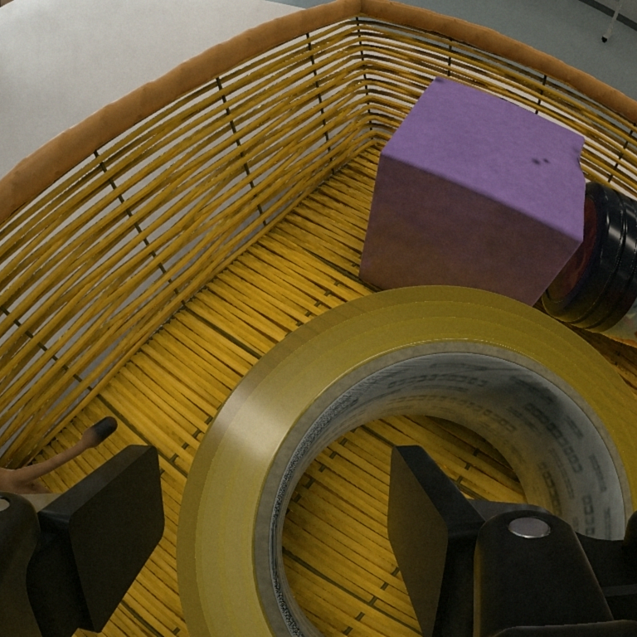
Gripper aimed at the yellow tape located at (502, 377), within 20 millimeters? No.
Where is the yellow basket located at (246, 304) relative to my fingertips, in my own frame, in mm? 14 to the left / 40 up / 64 forward
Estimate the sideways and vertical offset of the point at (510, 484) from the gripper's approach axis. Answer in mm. 72 to the right / 17 down
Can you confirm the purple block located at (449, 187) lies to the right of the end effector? Yes.
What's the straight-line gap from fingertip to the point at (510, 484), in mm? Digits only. 79
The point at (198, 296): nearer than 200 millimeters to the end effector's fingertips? Yes.
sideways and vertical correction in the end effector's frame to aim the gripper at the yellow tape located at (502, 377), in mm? 54 to the right / 22 up
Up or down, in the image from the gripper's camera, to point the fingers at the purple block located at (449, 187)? up
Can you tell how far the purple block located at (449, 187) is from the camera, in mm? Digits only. 100
